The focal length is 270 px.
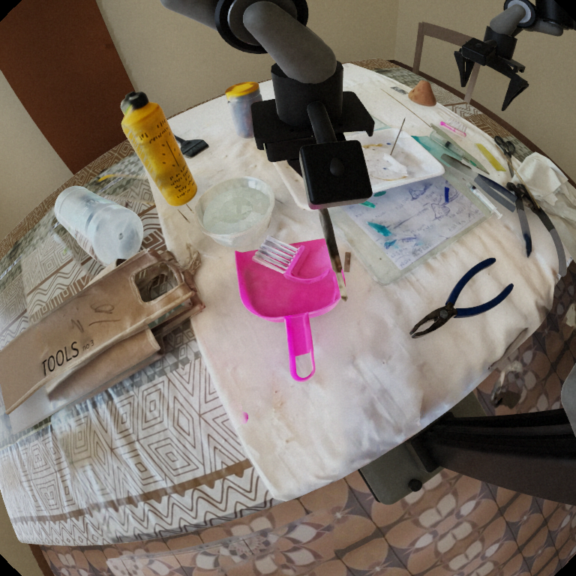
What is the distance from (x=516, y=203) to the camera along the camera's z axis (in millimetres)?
361

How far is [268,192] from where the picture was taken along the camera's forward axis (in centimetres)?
37.1

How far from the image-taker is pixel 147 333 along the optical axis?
0.304 metres

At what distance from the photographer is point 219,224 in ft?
1.186

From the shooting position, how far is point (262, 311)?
326 mm

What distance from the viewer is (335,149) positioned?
15.7cm

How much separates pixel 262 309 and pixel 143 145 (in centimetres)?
28.3

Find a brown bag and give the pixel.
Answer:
(94,334)

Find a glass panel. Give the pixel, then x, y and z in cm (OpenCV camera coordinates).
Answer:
[436, 229], at (21.8, -8.7, 35.1)

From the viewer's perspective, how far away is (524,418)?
0.294 metres

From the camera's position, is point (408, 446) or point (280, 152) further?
point (408, 446)

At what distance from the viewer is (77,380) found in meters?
0.269

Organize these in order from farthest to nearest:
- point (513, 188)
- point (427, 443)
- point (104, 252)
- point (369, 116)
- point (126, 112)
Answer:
point (427, 443) → point (513, 188) → point (104, 252) → point (126, 112) → point (369, 116)

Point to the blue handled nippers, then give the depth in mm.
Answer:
(447,311), 287 mm

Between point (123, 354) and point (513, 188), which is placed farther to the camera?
point (513, 188)

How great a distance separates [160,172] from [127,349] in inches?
10.22

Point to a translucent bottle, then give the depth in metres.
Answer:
(80,212), 0.339 metres

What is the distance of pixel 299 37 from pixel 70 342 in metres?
0.411

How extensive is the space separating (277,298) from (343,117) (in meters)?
0.217

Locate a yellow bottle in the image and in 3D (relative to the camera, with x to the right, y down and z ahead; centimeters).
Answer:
[139, 128], at (-19.8, -21.3, 27.9)

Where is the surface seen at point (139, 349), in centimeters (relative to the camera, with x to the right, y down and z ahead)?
(-18.3, 7.6, 29.1)

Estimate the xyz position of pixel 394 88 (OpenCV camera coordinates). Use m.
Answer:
(0.299, -0.558, 0.572)
